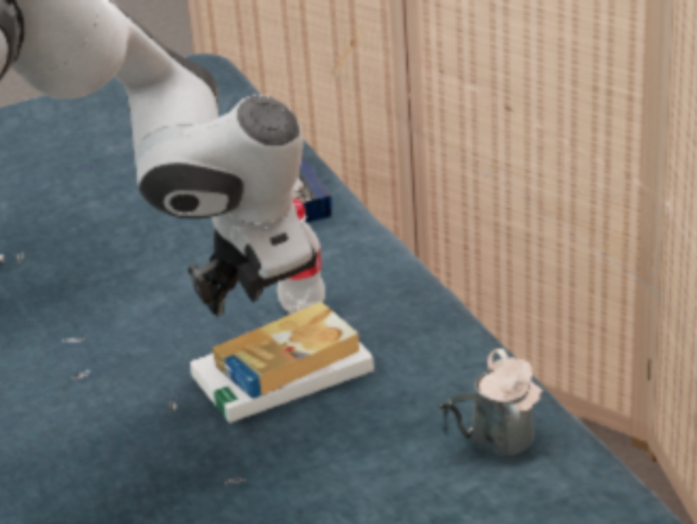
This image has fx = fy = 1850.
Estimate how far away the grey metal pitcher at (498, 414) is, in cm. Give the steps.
True span ≈ 10.6 cm
Edges: (453, 396), (534, 430)
Span in the image = √((534 - 453)² + (430 - 396)²) = 88 px
Depth = focal length · true span / span in the image = 1850 · 10.6 / 88 = 222.8 cm
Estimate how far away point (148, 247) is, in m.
2.52
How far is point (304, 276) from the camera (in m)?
2.31
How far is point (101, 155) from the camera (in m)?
2.73
